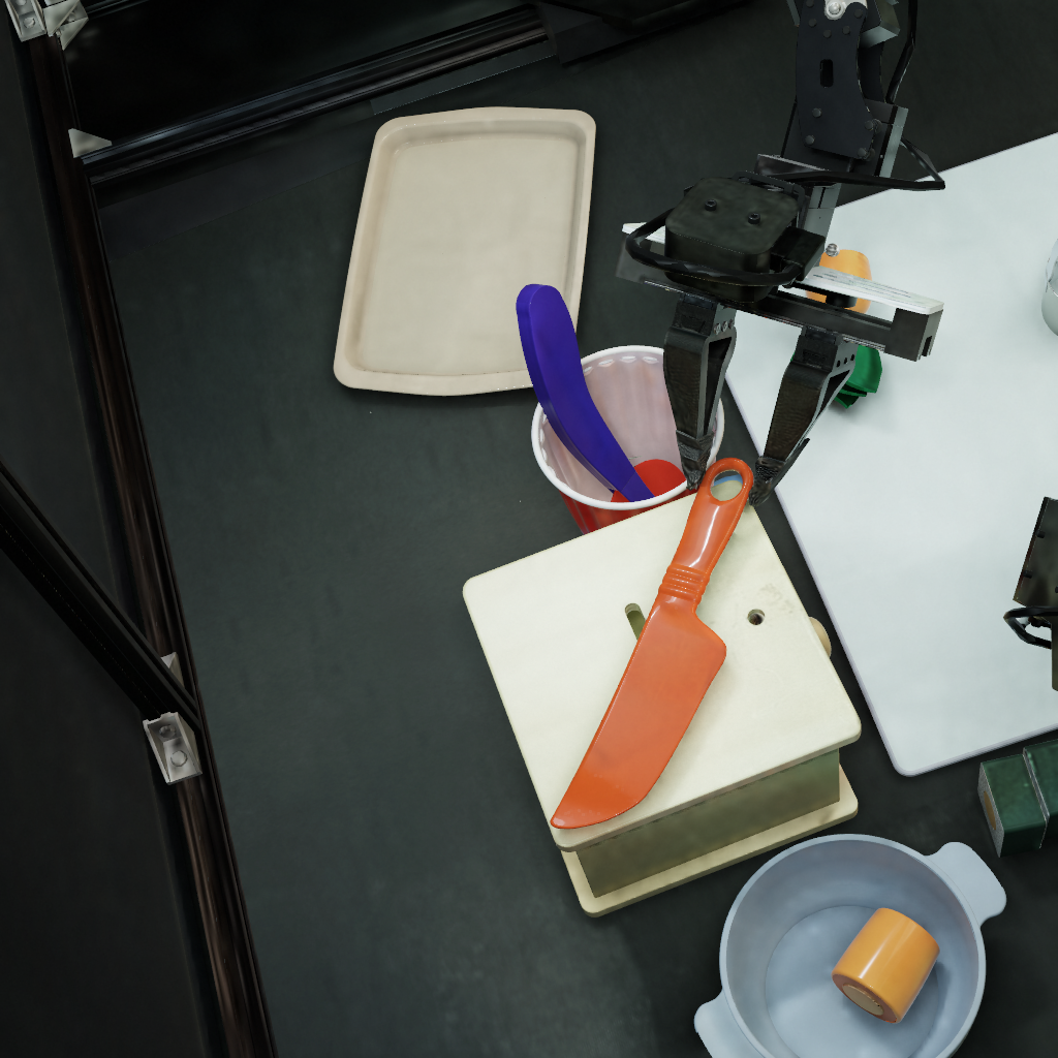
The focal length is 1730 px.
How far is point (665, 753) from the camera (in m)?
0.784
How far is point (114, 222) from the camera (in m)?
1.173
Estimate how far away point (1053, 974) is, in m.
0.828
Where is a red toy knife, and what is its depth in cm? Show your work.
Location: (641, 695)
Endpoints: (638, 639), (716, 674)
Apparent size = √((716 − 638)² + (674 − 639)²) = 85 px
True size ≈ 4.1 cm
Distance from the camera = focal length × true size / apparent size = 1730 × 4.1 / 85 = 83.4 cm
